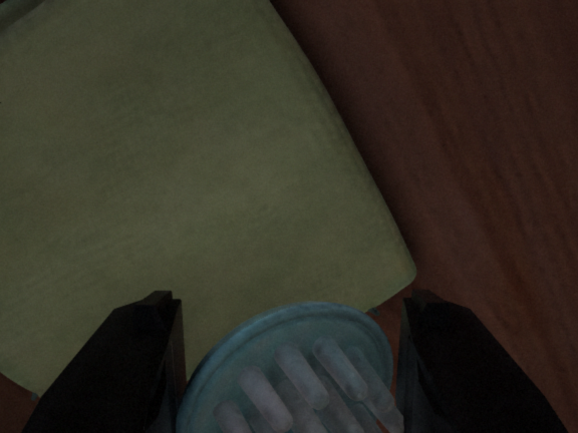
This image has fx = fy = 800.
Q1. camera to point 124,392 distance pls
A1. 11.0 cm

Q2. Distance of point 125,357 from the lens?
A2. 11.9 cm

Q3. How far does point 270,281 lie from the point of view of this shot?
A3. 19.3 cm

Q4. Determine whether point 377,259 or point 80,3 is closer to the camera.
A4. point 80,3

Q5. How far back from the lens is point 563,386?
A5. 23.8 cm

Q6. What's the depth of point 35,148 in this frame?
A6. 16.5 cm

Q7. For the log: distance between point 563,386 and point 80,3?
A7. 17.5 cm

